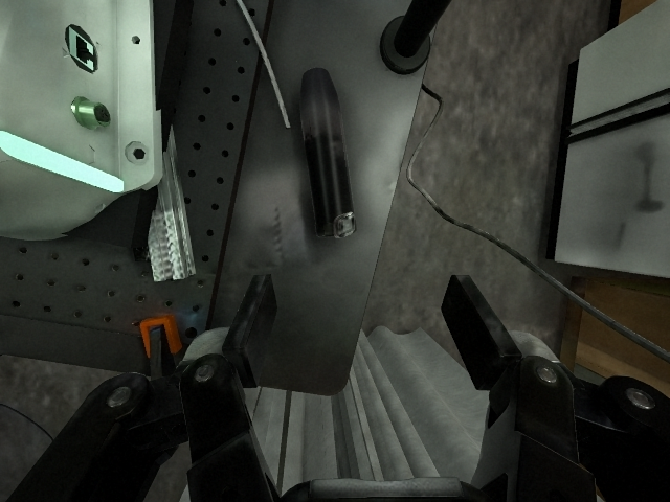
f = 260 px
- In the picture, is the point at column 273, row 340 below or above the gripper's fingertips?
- below
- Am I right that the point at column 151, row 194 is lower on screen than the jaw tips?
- no
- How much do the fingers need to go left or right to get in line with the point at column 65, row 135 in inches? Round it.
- left 6 in
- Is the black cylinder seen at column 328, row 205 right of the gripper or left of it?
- left
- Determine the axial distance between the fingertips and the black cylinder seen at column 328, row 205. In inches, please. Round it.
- ~5 in
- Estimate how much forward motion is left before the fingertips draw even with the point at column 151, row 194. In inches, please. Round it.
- ~4 in
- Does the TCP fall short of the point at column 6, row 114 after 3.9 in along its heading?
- no
